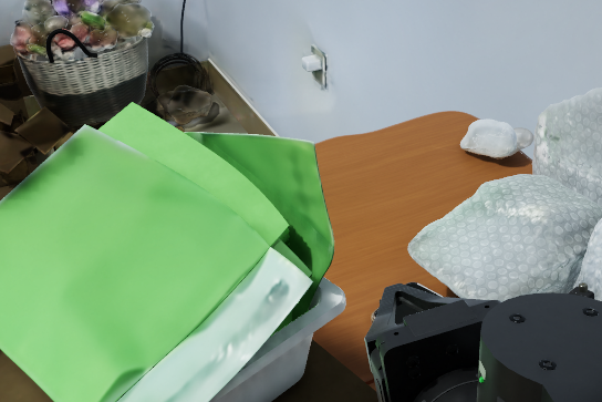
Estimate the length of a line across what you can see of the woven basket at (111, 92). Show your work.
Actual span: about 38.6 cm
Opposite edges: (24, 76), (147, 76)
Apparent span = 147 - 24 = 123 px
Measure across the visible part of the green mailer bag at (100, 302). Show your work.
Actual span: about 16.6 cm
Opposite edges: (28, 375), (210, 193)
Apparent span = sqrt((210 - 28)^2 + (375 - 193)^2) = 257 px
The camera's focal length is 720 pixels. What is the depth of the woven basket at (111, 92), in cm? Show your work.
Distance from the camera = focal length * actual span / apparent span = 720 * 38.6 / 123 = 226.0 cm
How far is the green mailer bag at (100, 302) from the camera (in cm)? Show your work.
Distance from the camera = focal length * actual span / apparent span = 720 * 16.6 / 257 = 46.5 cm
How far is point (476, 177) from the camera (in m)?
0.997
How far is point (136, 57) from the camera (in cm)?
237.0
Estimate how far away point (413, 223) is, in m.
0.912
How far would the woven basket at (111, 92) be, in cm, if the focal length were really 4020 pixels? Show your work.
Distance from the camera = focal length * actual span / apparent span = 4020 * 38.6 / 123 = 1261.6 cm
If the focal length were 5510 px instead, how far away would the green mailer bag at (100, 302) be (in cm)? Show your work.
Distance from the camera = focal length * actual span / apparent span = 5510 * 16.6 / 257 = 355.9 cm
